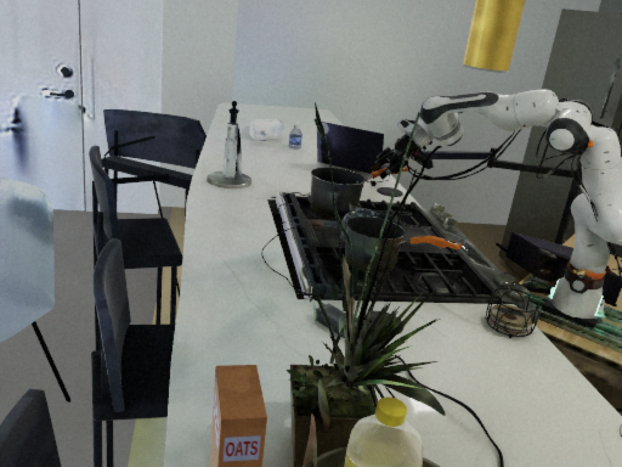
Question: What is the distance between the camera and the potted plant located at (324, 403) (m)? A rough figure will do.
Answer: 0.9 m

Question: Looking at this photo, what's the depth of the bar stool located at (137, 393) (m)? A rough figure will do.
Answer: 1.5 m

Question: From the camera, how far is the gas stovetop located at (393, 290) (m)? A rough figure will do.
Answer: 1.6 m

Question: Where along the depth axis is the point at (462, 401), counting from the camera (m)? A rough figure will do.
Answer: 1.2 m

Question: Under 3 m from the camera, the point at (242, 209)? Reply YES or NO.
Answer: YES

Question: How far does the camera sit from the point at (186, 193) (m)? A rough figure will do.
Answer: 3.2 m

